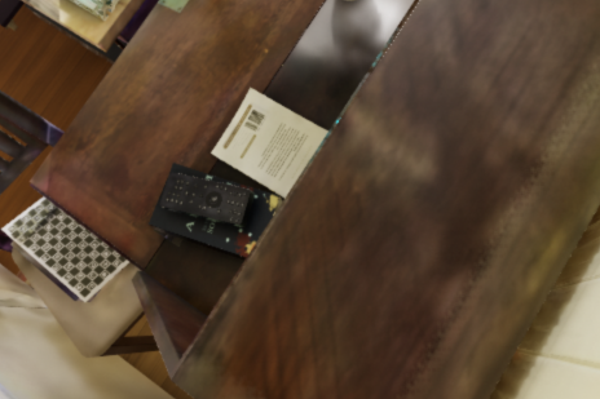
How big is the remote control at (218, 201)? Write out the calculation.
Real size ~ 14.4 cm
Opposite edges: (164, 189), (250, 209)
Apparent size = sqrt((250 - 164)**2 + (209 - 189)**2) = 88 px
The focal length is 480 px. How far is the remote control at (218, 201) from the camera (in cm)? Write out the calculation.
Depth = focal length * real size / apparent size = 480 * 14.4 / 88 = 78.5 cm
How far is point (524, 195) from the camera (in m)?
0.466
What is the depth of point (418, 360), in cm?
44.9
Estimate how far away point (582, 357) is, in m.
0.359
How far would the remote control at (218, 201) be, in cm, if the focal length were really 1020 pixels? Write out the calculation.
Depth = focal length * real size / apparent size = 1020 * 14.4 / 88 = 166.9 cm
